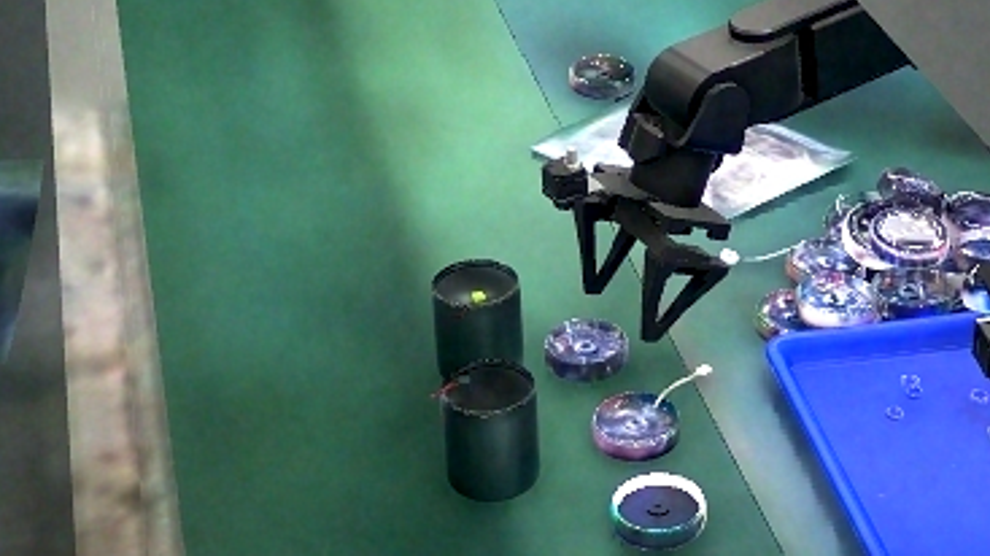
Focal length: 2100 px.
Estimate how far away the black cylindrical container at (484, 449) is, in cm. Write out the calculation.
Actual size ≈ 9.7 cm
Edges: (476, 362), (505, 498)
Size in pixels = √((505 − 476)² + (498 − 362)²) = 139 px
Distance = focal length × actual size / size in pixels = 2100 × 9.7 / 139 = 146.5 cm
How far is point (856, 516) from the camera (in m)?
1.39
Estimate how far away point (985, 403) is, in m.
1.55
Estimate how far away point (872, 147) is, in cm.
192.3
